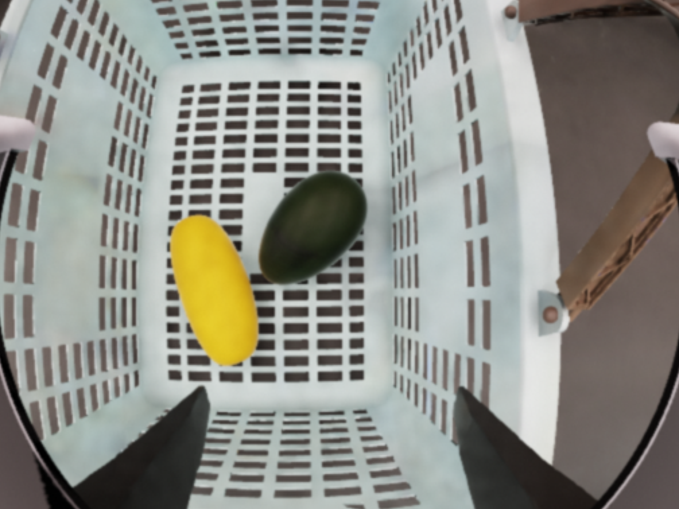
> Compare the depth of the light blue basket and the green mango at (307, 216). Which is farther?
The green mango, by depth.
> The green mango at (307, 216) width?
0.061 m, roughly.
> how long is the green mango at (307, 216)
My estimate is 0.098 m.
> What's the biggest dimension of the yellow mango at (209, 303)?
It comes to about 0.117 m.
